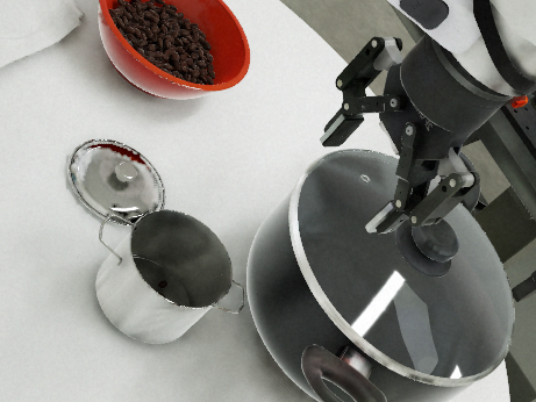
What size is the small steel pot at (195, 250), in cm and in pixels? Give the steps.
Actual span ≈ 11.0 cm
Edge pixels: (97, 296), (222, 243)
Span in pixels = √((222 - 97)² + (296 - 243)²) = 136 px
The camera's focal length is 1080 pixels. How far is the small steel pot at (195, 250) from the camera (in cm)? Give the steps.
Depth = focal length · actual span / span in pixels = 1080 · 11.0 / 136 = 87.4 cm
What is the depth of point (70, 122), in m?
0.97
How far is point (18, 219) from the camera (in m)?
0.88
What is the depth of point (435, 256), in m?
0.93
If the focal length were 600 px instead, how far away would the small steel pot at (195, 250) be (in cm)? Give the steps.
Depth = focal length · actual span / span in pixels = 600 · 11.0 / 136 = 48.5 cm
